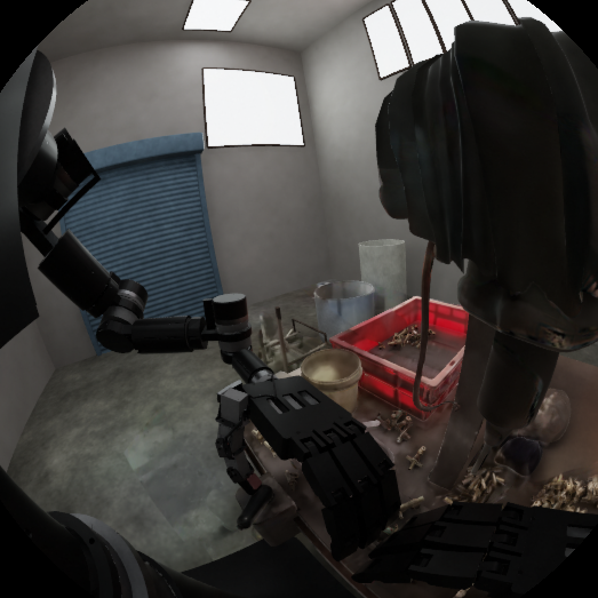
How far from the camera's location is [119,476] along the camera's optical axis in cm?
105.7

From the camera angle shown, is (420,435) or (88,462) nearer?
(420,435)

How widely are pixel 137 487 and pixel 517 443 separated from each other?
5.790ft

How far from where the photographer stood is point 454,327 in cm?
69.9

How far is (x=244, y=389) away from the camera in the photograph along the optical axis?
346 millimetres

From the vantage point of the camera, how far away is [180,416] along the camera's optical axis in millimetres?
1652

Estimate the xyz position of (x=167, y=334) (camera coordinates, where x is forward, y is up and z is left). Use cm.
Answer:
(45.2, -7.0, 25.9)

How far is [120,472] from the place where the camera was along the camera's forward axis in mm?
1086

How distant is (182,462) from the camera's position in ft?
4.05

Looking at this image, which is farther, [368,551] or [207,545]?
[207,545]

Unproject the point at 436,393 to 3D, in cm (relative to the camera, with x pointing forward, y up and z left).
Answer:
(41.5, -18.4, -26.2)

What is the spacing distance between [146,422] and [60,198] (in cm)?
187.9

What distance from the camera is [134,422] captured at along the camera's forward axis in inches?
61.80

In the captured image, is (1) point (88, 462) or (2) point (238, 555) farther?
(1) point (88, 462)

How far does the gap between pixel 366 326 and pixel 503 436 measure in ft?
1.81

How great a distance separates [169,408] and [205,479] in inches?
32.26

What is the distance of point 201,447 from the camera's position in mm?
1360

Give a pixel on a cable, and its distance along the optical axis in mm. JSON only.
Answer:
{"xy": [429, 268], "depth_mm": 245}
